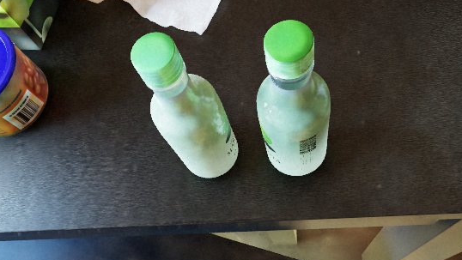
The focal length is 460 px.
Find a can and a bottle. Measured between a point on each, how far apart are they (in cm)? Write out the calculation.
Can: at (17, 106), depth ≈ 41.4 cm
Bottle: at (184, 112), depth ≈ 29.0 cm
Gap in the image plane ≈ 15.9 cm
Depth gap = 41.4 - 29.0 = 12.4 cm
Straight-line distance = √(gap in the image plane² + depth gap²) = √(15.9² + 12.4²) = 20.2 cm
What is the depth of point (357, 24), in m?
0.411
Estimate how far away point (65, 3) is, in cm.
48.9
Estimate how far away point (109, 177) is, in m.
0.407
